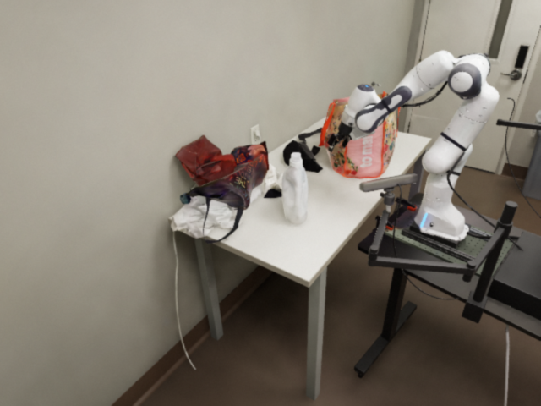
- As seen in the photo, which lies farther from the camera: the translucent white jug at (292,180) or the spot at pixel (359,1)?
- The spot at pixel (359,1).
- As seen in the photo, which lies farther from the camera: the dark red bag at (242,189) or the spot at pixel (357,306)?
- The spot at pixel (357,306).
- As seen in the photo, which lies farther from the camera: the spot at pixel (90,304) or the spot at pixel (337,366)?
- The spot at pixel (337,366).
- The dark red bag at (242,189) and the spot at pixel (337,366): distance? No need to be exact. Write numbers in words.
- Four feet.
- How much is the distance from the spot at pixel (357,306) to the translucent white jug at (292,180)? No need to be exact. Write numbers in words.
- Four feet.
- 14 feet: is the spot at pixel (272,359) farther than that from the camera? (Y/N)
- N.
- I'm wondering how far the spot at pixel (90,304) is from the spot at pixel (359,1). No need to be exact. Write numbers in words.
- Eight feet.
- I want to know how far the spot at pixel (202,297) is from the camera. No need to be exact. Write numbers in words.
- Seven feet.
